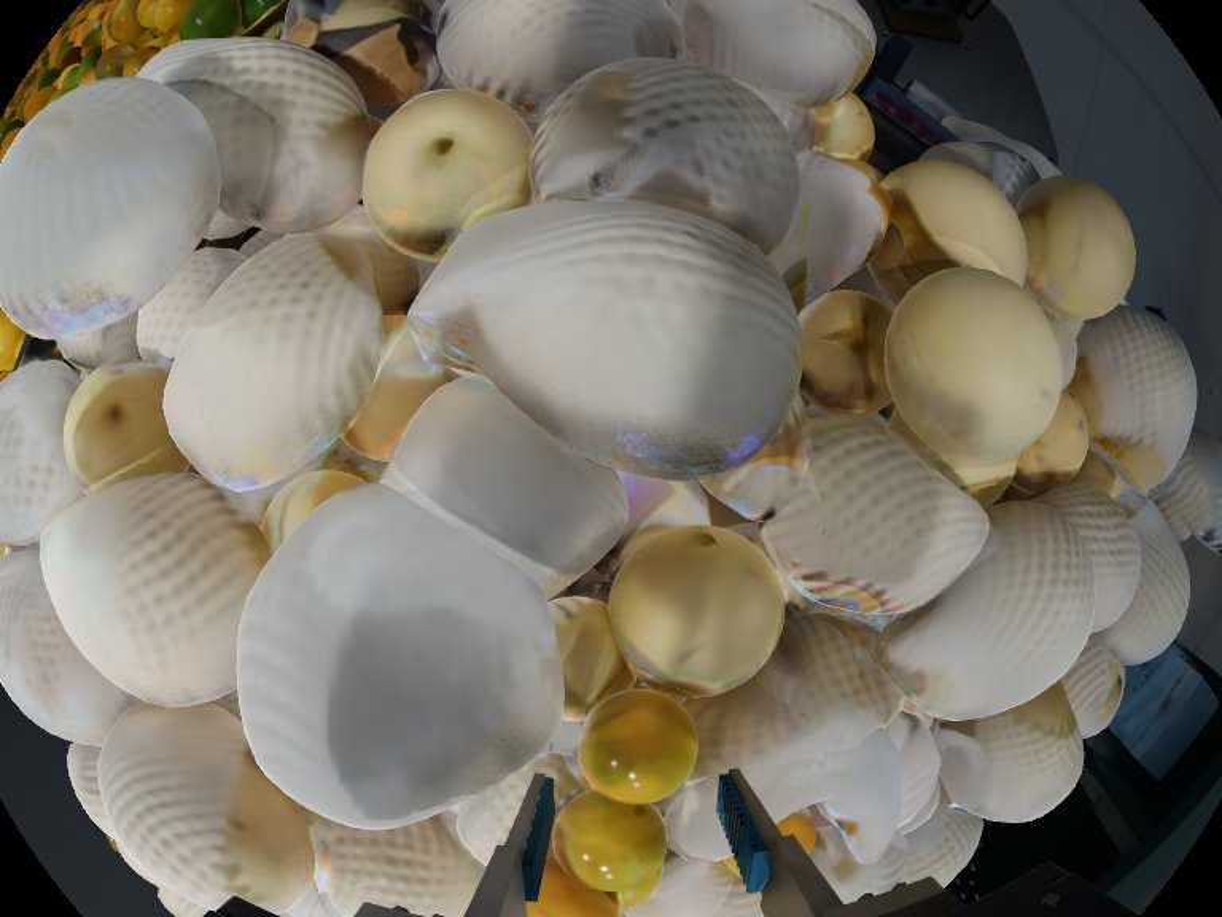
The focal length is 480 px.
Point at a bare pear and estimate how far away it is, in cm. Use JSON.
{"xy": [667, 626], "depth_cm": 17.4}
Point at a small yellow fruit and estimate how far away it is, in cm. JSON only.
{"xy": [624, 745], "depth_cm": 15.4}
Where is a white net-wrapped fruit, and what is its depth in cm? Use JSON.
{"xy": [705, 323], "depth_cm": 10.9}
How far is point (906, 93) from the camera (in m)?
0.286
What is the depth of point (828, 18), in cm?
13.9
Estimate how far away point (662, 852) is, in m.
0.151
